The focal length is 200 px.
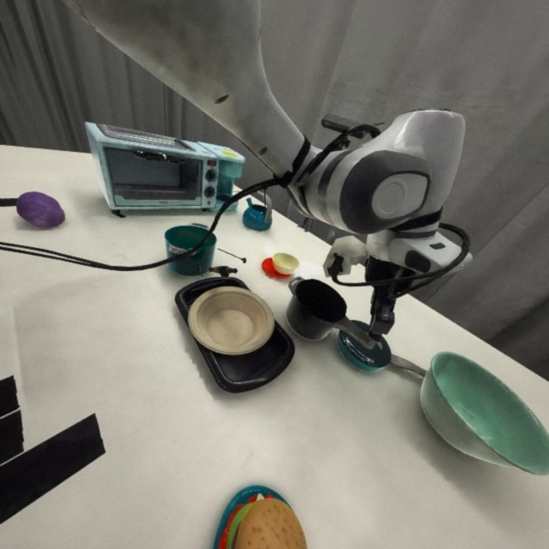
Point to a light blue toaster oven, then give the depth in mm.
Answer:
[115, 165], 517 mm

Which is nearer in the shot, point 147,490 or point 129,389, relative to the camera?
point 147,490

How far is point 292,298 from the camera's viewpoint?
0.418 meters

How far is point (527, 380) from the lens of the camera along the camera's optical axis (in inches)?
20.19

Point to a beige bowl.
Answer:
(237, 317)

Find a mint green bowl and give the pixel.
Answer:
[485,403]

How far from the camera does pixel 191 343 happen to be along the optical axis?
35.4 cm

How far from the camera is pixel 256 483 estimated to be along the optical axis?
24.1 cm

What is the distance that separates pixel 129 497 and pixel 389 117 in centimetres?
117.5

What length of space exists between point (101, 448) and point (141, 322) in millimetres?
178

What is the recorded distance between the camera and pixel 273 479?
0.247 metres

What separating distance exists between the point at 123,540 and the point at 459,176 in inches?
42.94

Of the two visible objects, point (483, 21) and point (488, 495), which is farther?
point (483, 21)

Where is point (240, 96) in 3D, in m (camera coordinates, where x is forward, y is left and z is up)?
(0.190, 0.032, 0.169)

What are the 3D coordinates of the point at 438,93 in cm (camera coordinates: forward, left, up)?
(69.9, -57.3, 62.9)

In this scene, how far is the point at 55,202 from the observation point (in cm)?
49.3

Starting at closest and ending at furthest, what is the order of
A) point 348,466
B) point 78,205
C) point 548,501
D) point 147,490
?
point 147,490 < point 348,466 < point 548,501 < point 78,205

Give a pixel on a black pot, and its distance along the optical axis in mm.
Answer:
(324, 312), 484 mm

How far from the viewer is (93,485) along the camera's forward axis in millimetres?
208

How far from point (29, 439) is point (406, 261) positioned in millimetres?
491

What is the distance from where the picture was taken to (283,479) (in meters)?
0.250
